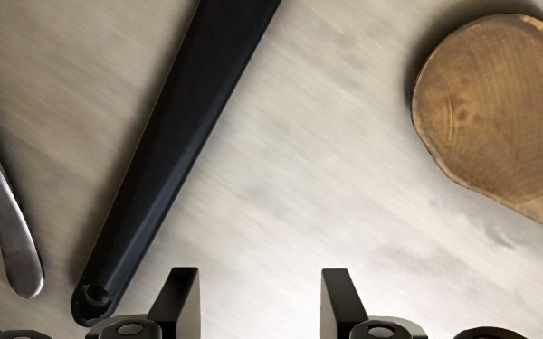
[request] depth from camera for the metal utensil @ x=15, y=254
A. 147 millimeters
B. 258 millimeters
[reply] B
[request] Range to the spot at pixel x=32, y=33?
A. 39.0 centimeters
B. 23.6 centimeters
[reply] B
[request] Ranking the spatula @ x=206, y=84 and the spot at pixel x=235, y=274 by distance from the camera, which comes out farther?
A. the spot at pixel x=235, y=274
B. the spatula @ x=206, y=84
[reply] A
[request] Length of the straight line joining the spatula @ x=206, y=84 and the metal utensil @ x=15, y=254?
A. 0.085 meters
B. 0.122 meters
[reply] B
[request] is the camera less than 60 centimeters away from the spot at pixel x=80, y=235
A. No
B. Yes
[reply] B
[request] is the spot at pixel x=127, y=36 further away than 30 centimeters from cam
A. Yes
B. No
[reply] B
